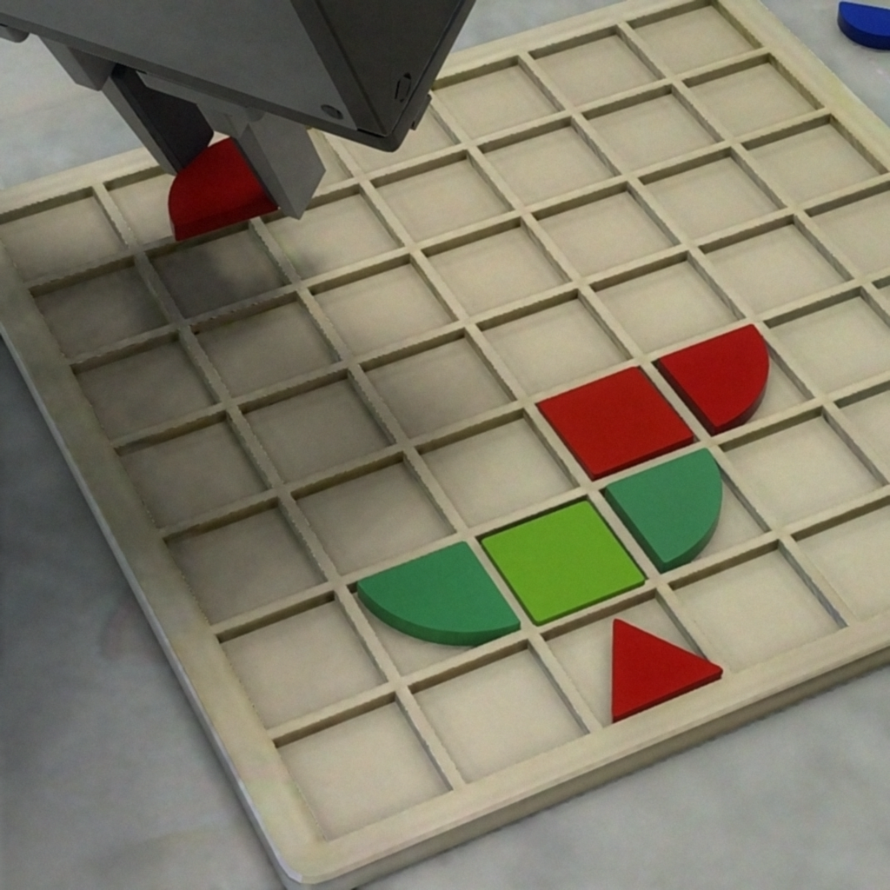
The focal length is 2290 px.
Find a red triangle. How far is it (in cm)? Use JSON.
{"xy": [651, 679], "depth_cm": 44.2}
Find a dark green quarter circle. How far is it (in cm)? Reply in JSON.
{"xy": [450, 605], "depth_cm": 45.6}
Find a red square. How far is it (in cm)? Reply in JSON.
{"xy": [599, 428], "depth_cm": 49.1}
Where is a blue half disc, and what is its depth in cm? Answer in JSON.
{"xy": [852, 16], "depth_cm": 60.2}
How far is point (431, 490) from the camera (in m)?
0.481
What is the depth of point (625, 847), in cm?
42.5
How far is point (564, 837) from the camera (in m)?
0.427
